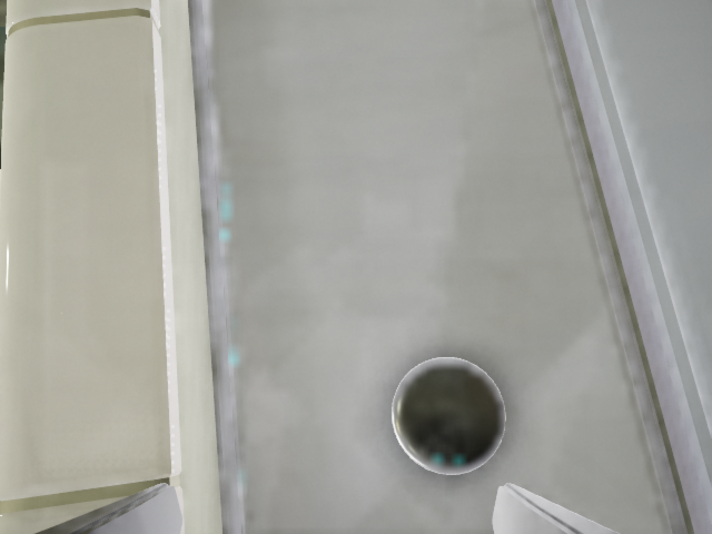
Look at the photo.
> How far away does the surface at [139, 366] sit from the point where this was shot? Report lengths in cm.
Somewhere near 16.4cm.
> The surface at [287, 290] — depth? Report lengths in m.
It's roughly 0.186m from the lens.
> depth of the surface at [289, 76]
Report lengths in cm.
20.7cm from the camera.
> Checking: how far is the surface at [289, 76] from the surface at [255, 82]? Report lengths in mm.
I get 13mm.
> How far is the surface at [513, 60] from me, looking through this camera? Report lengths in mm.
Roughly 211mm.
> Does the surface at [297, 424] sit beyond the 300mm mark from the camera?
nope
